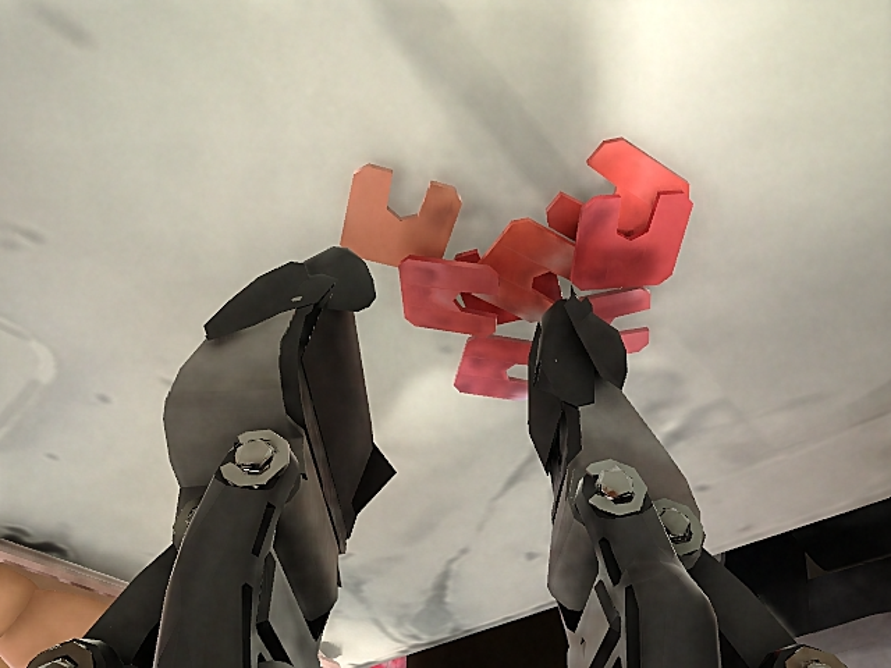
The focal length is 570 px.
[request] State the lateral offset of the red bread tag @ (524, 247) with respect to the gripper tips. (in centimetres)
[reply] right: 1.5 cm
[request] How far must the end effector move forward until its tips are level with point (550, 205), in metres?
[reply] 0.012 m
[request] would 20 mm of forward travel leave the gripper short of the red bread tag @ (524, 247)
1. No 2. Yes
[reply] 1
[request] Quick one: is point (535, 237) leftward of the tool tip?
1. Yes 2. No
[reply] 2
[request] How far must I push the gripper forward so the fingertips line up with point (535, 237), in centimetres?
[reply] 0.9 cm
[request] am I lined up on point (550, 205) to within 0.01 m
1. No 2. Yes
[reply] 1
